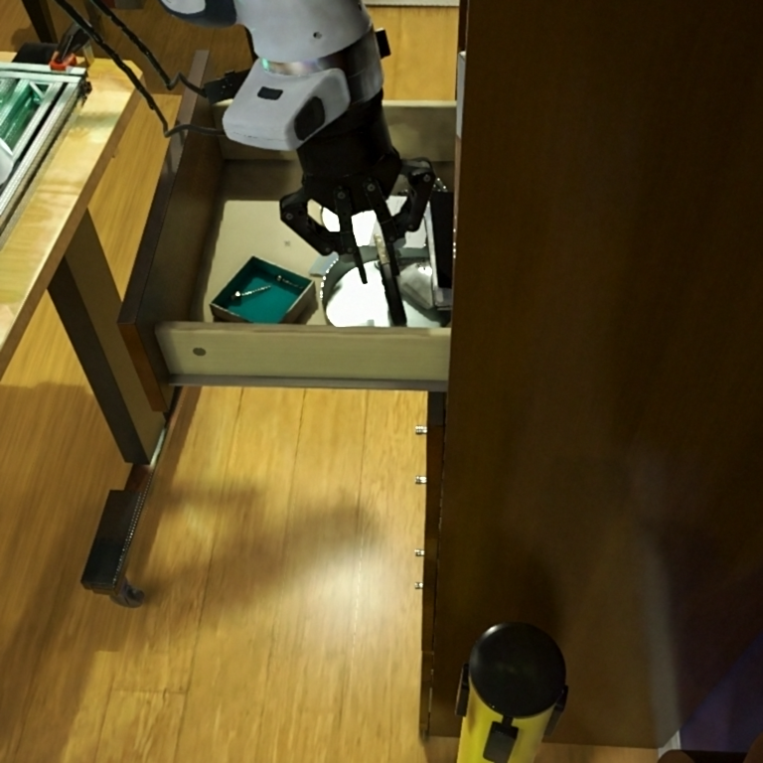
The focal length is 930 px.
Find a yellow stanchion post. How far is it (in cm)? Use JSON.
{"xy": [503, 715], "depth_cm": 61.3}
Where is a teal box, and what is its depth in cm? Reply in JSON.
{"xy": [262, 274], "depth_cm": 89.3}
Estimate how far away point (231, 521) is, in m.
1.842
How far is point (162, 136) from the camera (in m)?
2.531
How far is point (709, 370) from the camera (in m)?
0.704
